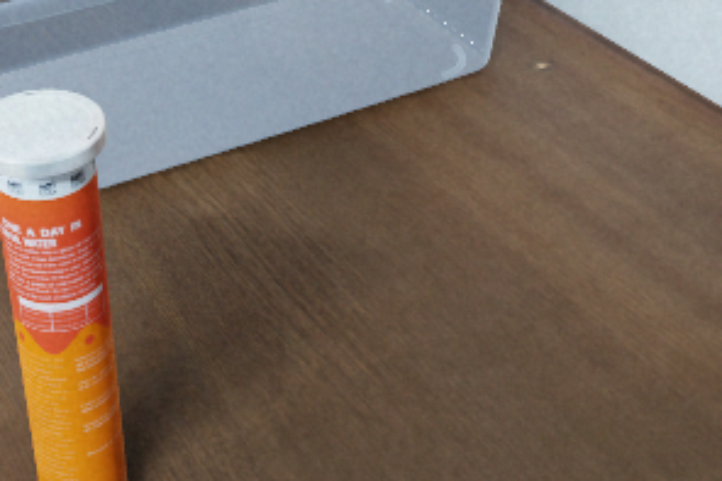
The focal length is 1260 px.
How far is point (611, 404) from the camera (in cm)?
42.2
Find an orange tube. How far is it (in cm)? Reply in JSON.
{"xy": [74, 372], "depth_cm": 35.1}
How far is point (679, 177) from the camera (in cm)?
52.6
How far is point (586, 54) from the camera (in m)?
0.609
